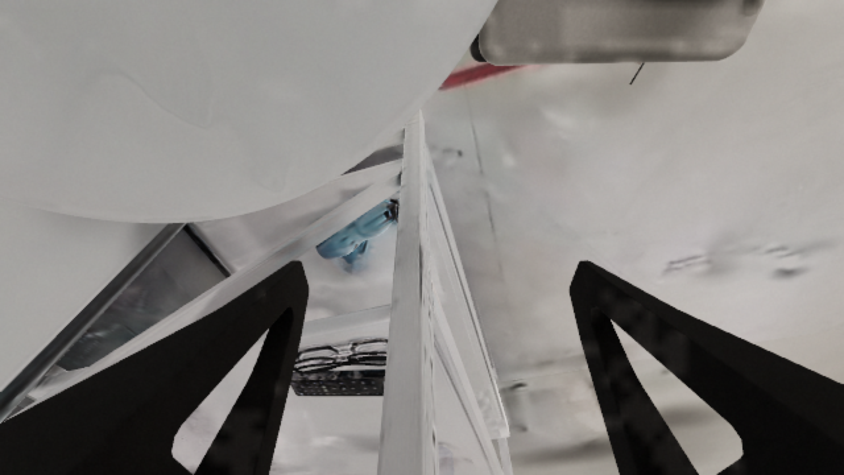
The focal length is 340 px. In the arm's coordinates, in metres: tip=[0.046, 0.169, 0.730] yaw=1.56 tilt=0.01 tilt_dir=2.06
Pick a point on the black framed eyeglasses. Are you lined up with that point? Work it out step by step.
Black framed eyeglasses: pixel (377, 356)
Spot straight below the gripper: (421, 21)
Gap right in the picture: about -0.057 m
Gap up in the picture: about -0.291 m
Picture right, in the arm's axes = (cos(yaw), sin(yaw)) = (cos(1.56), sin(1.56)) = (0.011, 1.000)
Picture up, in the arm's axes = (-sin(yaw), cos(yaw)) = (-1.000, 0.011)
Move = gap right * picture right + gap up * picture up = -0.057 * (0.011, 1.000) + (-0.291) * (-1.000, 0.011) = (0.290, -0.060) m
New position = tip + move = (0.046, 0.169) + (0.290, -0.060) = (0.336, 0.109) m
Distance to move = sqrt(0.290^2 + (-0.060)^2) = 0.296 m
Lined up (within 0.02 m)? 0.296 >= 0.02, so no
